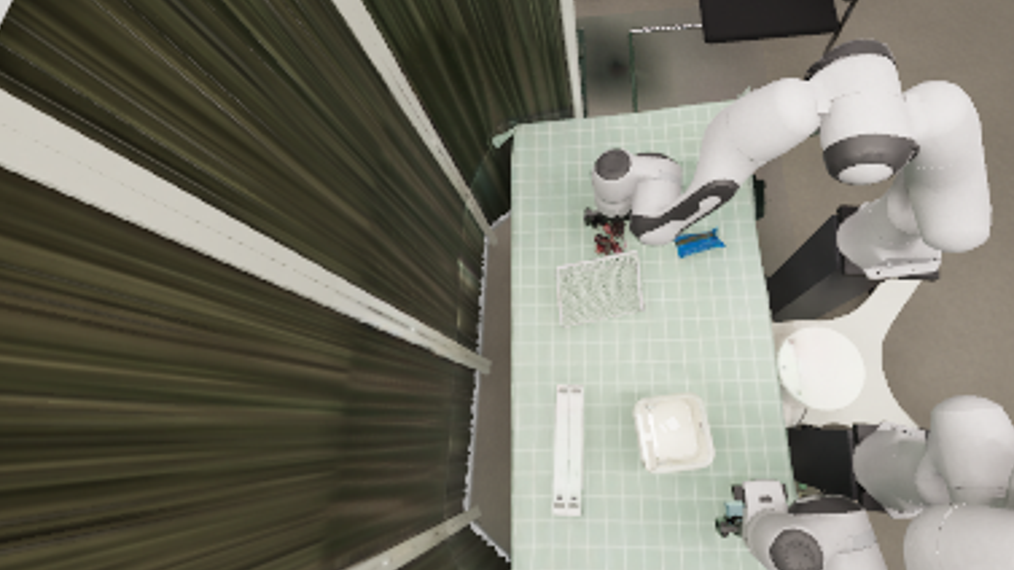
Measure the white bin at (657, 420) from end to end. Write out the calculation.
True size ≈ 15.7 cm
Edge pixels: (667, 395), (679, 470)
Size in the image = √((679 − 667)² + (470 − 395)²) = 76 px
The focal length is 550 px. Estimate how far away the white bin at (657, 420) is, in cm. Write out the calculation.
Distance from the camera = focal length × true size ÷ size in the image = 550 × 15.7 ÷ 76 = 113.6 cm
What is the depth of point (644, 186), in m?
1.073
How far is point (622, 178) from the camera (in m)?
1.044
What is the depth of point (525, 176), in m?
1.485
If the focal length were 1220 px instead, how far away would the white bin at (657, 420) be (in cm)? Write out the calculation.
Distance from the camera = focal length × true size ÷ size in the image = 1220 × 15.7 ÷ 76 = 252.0 cm
